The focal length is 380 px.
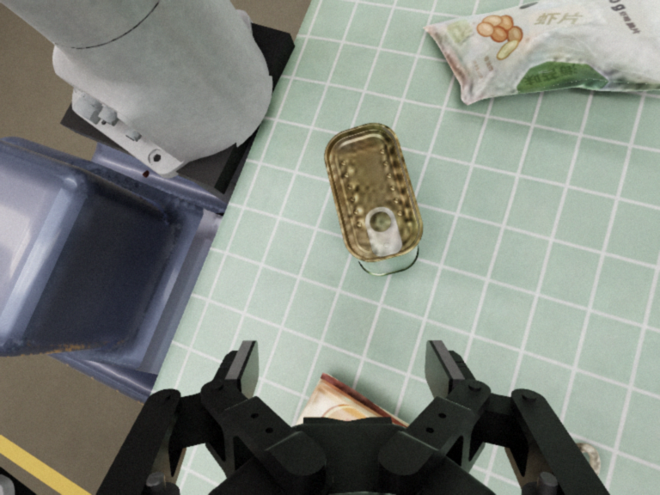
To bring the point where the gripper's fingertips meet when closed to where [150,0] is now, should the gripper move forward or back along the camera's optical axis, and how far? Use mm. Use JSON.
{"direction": "forward", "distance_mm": 34}

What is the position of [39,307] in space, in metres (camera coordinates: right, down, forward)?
(-0.293, 0.060, 0.386)

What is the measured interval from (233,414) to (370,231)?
161 millimetres

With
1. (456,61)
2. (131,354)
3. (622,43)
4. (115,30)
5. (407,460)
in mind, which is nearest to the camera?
(407,460)

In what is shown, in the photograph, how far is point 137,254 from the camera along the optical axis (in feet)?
1.610

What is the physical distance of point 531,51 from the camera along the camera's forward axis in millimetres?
299

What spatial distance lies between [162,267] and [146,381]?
12.01 inches

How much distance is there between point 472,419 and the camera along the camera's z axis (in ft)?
0.433

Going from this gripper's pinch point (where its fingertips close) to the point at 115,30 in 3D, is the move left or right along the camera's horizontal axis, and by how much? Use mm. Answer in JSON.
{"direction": "left", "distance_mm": 138}

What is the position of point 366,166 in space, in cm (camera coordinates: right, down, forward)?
(2.6, -5.8, 27.2)

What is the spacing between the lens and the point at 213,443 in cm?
14.7

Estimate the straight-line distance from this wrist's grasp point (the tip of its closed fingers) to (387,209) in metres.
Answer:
0.106

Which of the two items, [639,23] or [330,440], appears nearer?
[330,440]

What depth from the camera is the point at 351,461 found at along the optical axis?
115 millimetres

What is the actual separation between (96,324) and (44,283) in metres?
0.098

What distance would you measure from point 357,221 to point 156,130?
191 mm

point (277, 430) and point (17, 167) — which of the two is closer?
point (277, 430)

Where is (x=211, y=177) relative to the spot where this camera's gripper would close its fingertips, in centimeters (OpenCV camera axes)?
(-11.8, -12.1, 16.2)

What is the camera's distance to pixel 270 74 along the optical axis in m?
0.373

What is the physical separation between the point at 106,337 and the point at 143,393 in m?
0.280

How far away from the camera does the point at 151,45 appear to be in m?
0.255

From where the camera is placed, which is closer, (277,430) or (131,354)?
(277,430)

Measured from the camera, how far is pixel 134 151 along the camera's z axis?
15.02 inches

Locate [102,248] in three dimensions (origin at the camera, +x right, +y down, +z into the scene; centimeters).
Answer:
(-25.8, 0.1, 43.5)

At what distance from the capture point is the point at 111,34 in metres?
0.237

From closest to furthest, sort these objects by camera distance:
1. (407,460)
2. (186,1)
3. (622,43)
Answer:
(407,460) → (186,1) → (622,43)

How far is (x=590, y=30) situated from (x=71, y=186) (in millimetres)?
479
